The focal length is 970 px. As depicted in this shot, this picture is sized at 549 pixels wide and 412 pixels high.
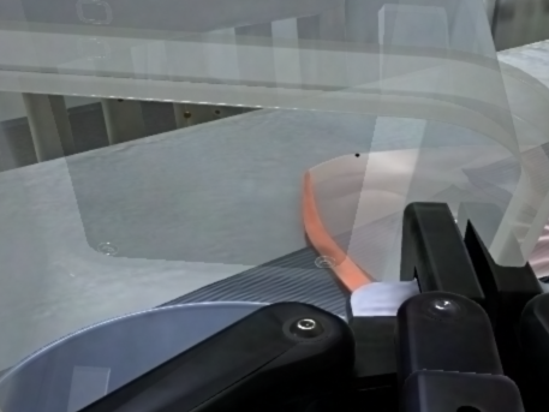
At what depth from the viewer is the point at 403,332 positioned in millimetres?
120

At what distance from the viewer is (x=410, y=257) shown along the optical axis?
159 millimetres

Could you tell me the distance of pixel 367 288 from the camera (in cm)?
14.1

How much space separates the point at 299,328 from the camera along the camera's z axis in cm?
11.9

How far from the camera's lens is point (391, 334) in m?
0.130

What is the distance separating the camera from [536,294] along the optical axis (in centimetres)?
13.4

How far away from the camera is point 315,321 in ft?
0.393

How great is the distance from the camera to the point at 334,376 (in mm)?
116

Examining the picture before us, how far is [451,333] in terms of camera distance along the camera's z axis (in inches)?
4.67
